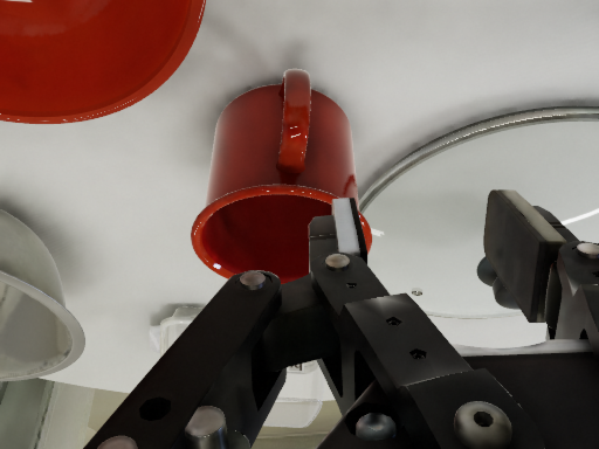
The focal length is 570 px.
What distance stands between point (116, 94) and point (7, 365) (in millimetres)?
298

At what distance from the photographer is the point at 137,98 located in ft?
0.806

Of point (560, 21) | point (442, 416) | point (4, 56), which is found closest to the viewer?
point (442, 416)

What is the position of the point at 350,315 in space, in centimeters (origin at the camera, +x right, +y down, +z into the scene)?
(0.9, 1.6, 9.8)

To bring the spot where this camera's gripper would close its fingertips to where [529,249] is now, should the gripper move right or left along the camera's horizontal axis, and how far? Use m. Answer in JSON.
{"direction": "right", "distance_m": 0.019}

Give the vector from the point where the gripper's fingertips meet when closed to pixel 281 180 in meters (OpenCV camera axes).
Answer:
(-0.044, -0.020, 0.095)

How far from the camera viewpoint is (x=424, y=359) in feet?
0.281

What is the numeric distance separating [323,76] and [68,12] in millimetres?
128

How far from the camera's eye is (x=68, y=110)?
253 mm

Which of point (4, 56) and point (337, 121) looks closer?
point (4, 56)

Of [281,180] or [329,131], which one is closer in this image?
[281,180]

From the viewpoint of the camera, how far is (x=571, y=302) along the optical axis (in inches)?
4.29

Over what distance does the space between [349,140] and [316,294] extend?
20.3 cm

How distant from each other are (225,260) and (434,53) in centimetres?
15.6

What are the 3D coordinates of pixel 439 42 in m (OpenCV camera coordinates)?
(0.071, -0.092, 0.291)

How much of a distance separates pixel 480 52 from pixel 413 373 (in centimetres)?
25.2

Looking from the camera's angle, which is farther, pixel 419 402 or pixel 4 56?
pixel 4 56

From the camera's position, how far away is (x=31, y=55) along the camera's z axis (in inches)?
10.32

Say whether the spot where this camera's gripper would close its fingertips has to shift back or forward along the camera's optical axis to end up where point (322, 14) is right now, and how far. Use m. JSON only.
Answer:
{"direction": "forward", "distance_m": 0.107}

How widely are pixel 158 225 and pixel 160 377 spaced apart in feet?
1.090

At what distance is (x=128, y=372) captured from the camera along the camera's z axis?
638mm

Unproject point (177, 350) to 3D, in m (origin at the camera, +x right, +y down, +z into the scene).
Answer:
(-0.021, 0.022, 0.100)

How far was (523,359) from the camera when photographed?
9.5cm

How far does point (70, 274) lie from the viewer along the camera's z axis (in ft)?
1.538

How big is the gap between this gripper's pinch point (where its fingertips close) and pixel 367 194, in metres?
0.201

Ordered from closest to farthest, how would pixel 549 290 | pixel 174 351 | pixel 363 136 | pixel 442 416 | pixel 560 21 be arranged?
pixel 442 416
pixel 174 351
pixel 549 290
pixel 560 21
pixel 363 136

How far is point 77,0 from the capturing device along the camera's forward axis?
0.261m
